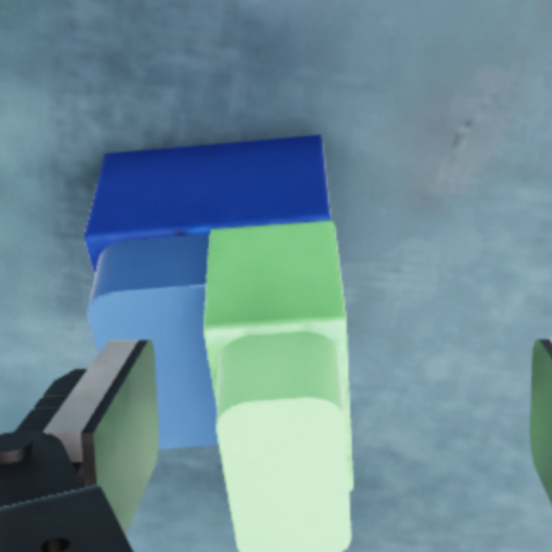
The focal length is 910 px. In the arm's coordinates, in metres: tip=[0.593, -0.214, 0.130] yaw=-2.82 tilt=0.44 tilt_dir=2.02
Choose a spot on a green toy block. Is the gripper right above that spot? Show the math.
Green toy block: at (280, 352)
Spot straight below the gripper: (310, 52)
Error right in the picture ≈ -0.011 m
Error up in the picture ≈ -0.030 m
Picture right, in the arm's axes = (cos(yaw), sin(yaw)) = (cos(-2.82), sin(-2.82)) = (-0.949, -0.316)
Picture up, in the arm's axes = (-sin(yaw), cos(yaw)) = (0.316, -0.949)
Move = error right × picture right + error up × picture up = -0.011 × (-0.949, -0.316) + (-0.030) × (0.316, -0.949) = (0.001, 0.032) m
New position = tip + move = (0.593, -0.214) + (0.001, 0.032) = (0.594, -0.182) m
Distance to move = √(0.001² + 0.032²) = 0.032 m
Lined up (within 0.02 m)? 0.032 ≥ 0.02, so no
